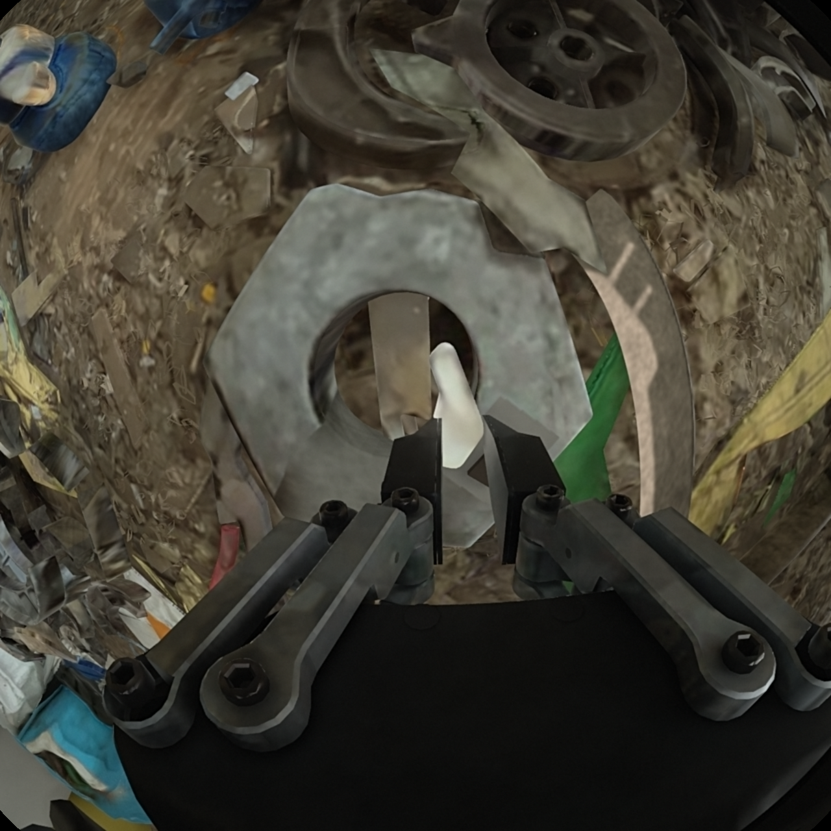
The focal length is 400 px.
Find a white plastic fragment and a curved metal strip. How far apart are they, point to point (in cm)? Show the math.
White plastic fragment: at (441, 361), depth ~ 12.4 cm
Curved metal strip: at (728, 165), depth ~ 13.3 cm
Offset in the image plane ~ 19.6 cm
Depth offset = 13.3 - 12.4 = 0.9 cm
Straight-line distance = sqrt(offset in the image plane**2 + depth offset**2) = sqrt(19.6**2 + 0.9**2) = 19.6 cm
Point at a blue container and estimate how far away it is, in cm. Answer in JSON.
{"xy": [87, 112], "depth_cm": 15.5}
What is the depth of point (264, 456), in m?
0.180
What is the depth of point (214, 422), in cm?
21.4
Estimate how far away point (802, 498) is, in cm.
18.9
